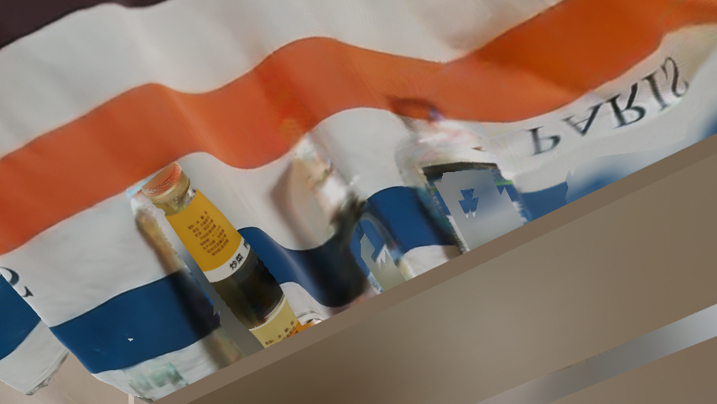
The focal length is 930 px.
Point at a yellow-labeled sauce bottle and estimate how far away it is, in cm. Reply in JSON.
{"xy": [244, 275], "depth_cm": 74.6}
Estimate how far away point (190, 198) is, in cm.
70.5
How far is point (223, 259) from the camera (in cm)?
73.2
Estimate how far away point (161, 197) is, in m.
0.69
